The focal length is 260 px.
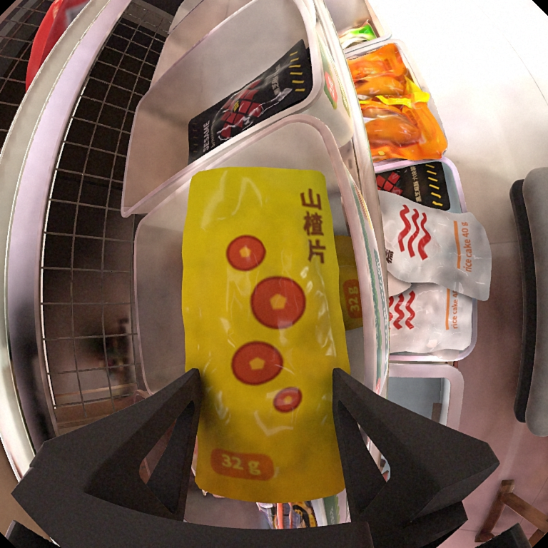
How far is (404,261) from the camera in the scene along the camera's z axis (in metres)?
0.287

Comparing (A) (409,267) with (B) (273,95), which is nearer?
(B) (273,95)

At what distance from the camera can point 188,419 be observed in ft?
0.292

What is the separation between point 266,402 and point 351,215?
0.091 m

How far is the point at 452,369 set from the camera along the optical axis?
0.836 ft

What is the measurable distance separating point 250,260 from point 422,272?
242mm

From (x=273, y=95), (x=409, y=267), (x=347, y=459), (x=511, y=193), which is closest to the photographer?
(x=347, y=459)

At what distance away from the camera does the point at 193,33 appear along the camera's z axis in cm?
35.1

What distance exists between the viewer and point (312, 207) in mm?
130

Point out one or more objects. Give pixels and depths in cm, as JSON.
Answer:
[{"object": "white packet", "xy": [415, 259], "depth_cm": 27.9}, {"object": "yellow packet", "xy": [272, 274], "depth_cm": 11.6}]

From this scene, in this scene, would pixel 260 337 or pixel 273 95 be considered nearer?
pixel 260 337

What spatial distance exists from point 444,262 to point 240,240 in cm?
25.3

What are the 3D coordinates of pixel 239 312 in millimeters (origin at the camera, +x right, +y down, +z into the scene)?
(-15, 17, 109)

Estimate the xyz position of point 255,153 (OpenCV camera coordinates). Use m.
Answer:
(-0.013, -0.085, 0.168)

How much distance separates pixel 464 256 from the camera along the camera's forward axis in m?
0.245

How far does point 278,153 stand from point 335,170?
6.8 centimetres

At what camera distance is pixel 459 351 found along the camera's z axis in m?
0.254

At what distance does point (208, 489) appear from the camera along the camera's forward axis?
90 millimetres
